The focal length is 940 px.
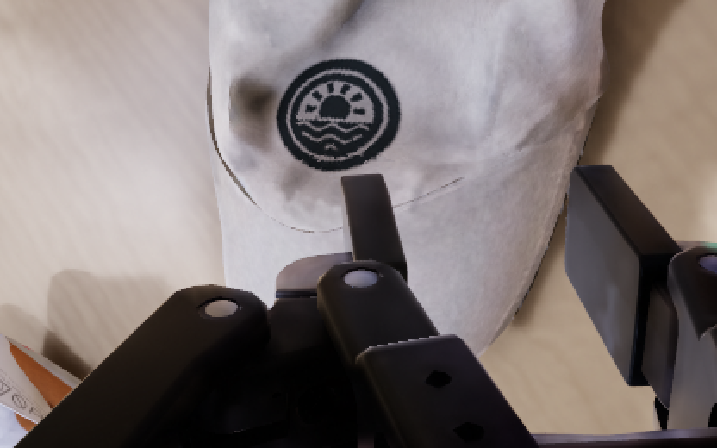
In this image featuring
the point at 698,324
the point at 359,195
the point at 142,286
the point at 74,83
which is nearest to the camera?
the point at 698,324

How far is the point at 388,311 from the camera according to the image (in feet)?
0.383

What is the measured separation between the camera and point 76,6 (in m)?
0.347

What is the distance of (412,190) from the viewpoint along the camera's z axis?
0.260 metres

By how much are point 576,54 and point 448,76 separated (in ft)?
0.115

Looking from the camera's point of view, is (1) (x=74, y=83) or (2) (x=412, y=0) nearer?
(2) (x=412, y=0)

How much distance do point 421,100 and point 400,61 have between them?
0.048 ft

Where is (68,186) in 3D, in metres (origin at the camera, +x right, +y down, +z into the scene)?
(-0.122, -0.015, 0.389)

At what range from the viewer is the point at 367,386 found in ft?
0.335

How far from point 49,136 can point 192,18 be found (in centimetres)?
9.3

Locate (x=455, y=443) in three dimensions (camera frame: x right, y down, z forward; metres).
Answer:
(0.009, 0.020, 0.088)

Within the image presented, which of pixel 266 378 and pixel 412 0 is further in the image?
pixel 412 0

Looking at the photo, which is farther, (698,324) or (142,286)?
(142,286)

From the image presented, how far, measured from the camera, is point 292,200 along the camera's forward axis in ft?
0.909

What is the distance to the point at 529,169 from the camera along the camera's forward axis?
271 mm

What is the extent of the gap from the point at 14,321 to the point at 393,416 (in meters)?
0.384

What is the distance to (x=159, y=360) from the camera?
0.355ft

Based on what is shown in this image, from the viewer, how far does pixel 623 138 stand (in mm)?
291

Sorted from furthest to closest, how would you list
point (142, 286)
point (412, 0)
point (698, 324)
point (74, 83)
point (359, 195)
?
point (142, 286) → point (74, 83) → point (412, 0) → point (359, 195) → point (698, 324)

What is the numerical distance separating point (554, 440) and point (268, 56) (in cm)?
20.5

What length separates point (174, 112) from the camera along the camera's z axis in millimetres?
351

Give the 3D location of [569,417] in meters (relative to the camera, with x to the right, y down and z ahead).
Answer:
(0.074, 0.068, 0.343)

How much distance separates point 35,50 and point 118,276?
10.1 centimetres
